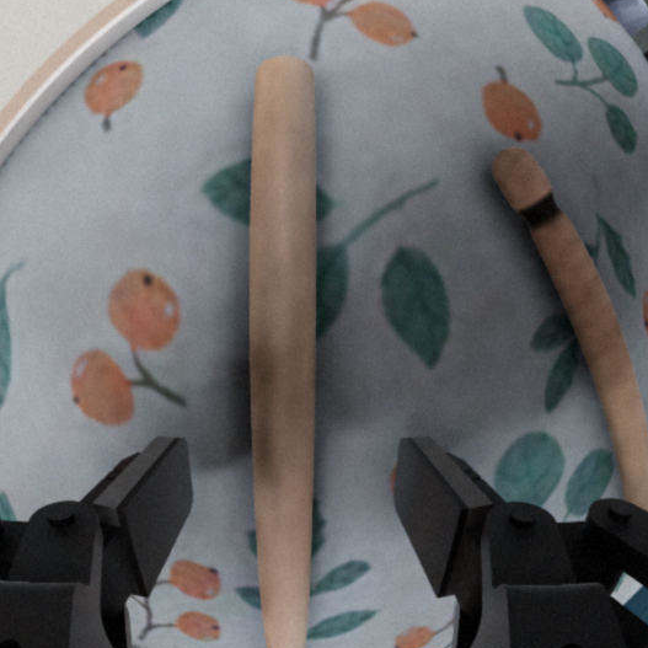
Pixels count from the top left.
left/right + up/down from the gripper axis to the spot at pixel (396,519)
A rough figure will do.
3 cm to the right / 3 cm down
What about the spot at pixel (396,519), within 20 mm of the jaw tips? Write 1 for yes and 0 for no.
0
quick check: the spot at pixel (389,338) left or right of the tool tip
Right
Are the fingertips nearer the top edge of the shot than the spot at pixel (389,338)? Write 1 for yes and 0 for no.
0
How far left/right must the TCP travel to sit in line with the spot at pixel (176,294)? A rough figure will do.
3 cm to the left
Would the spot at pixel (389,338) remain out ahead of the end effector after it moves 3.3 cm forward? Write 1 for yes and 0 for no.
0
